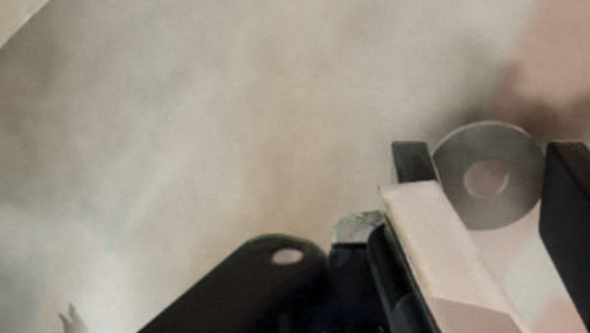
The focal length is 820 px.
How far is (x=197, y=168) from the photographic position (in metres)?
0.170

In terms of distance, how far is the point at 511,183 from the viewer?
0.167m

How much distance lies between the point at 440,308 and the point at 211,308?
0.032 m

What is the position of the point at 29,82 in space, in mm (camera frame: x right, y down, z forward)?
(-56, -18, 172)

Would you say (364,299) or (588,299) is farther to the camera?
(588,299)

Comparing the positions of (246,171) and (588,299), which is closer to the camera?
(588,299)

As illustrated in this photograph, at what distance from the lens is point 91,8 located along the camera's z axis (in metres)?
0.162

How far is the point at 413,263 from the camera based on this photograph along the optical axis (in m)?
0.102

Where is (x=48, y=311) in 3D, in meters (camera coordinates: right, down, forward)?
(-0.061, 0.035, 0.201)

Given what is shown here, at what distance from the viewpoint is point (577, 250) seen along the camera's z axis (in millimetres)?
145

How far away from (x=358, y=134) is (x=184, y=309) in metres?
0.079

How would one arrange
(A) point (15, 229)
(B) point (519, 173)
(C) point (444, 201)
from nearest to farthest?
(C) point (444, 201)
(B) point (519, 173)
(A) point (15, 229)

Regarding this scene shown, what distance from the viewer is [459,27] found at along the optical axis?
0.166 m

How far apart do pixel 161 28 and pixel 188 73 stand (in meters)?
0.010

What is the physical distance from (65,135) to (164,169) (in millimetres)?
24

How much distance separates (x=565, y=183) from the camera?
0.496ft

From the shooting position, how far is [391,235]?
4.55 inches
